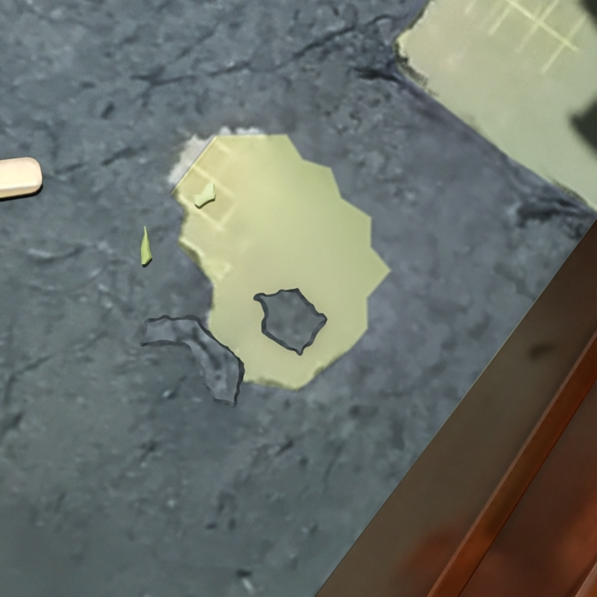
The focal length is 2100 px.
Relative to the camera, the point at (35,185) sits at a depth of 0.636 m.
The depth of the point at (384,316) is 0.637 m.
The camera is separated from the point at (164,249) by 0.637 m.
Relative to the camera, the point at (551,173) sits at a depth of 0.645 m.
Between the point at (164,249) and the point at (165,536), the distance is 0.086 m.
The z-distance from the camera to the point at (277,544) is 0.627 m.
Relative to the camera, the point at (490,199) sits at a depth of 0.643 m.
